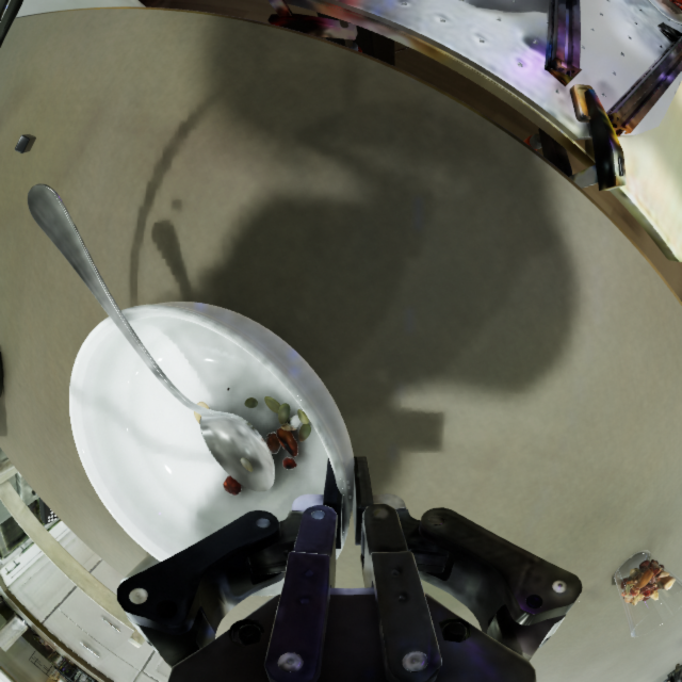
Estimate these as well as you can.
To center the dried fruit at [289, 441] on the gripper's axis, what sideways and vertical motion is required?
Go 3.1 cm to the left and 0.3 cm up.
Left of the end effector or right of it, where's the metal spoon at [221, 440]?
Left for the metal spoon at [221, 440].
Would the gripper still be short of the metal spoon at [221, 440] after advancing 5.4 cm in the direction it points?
nope
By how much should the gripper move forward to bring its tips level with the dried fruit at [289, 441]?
2.5 cm more.
